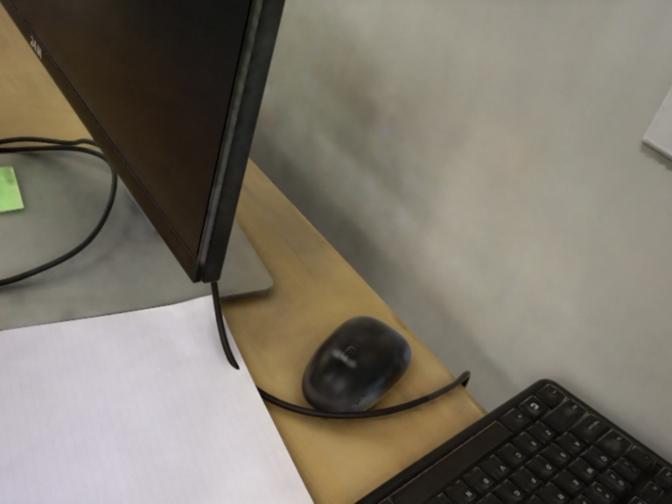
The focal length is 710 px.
<question>Find the distance between the point at (43, 178) and the camera. A rough figure will do.</question>
<answer>Depth: 65cm.</answer>
<question>Does the point at (639, 266) appear deeper in the image than the point at (66, 38)? (yes/no)</question>
<answer>yes</answer>
<question>Let me know how far beyond the point at (259, 23) the point at (577, 159) sits along the viewing direction. A rough figure will do.</question>
<answer>The gap is 27cm.</answer>
<question>Depth of the black computer mouse near (357, 364) from the viewer? A rough figure will do.</question>
<answer>The camera is 52cm from the black computer mouse near (357, 364).</answer>
<question>I want the one farther from the camera, the point at (128, 373) or the point at (272, 252).</question>
<answer>The point at (272, 252), it's more distant.</answer>
<question>How distant is the point at (577, 159) from the black computer mouse near (357, 364)? A rough figure will do.</question>
<answer>Around 23cm, point to point.</answer>
